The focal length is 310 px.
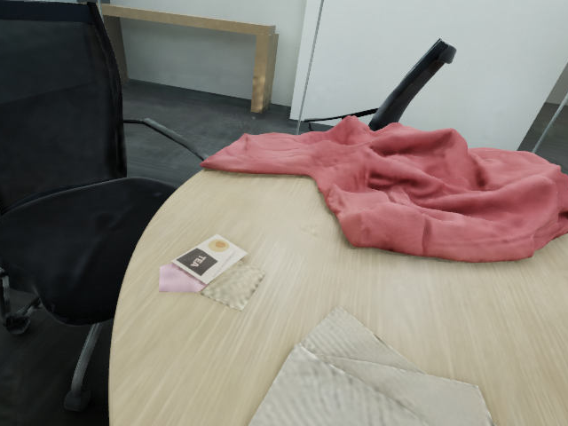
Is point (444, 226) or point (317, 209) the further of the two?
point (317, 209)

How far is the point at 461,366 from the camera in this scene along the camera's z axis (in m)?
0.272

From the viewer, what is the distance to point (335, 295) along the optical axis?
1.045ft

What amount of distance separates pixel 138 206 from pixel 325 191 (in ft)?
1.979

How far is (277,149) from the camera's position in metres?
0.591

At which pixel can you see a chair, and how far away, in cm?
(390,110), 86.7 cm

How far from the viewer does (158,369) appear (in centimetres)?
22.9

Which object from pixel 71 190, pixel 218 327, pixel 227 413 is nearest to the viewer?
pixel 227 413

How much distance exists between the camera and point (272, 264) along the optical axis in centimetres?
34.5

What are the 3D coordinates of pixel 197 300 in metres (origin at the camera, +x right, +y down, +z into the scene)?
(-0.083, 0.083, 0.288)

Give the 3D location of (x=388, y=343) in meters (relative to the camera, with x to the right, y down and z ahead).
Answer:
(0.092, 0.116, 0.281)

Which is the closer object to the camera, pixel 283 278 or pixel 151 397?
pixel 151 397

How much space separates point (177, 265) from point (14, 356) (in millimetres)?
987

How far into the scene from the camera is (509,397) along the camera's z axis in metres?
0.256

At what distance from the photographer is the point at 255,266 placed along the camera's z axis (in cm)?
33.7

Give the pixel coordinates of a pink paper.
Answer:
(175, 281)

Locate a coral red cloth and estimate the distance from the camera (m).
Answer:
[461, 190], 0.478 m

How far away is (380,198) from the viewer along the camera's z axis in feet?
1.424

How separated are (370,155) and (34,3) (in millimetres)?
879

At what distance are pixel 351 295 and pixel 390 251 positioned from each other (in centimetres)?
10.2
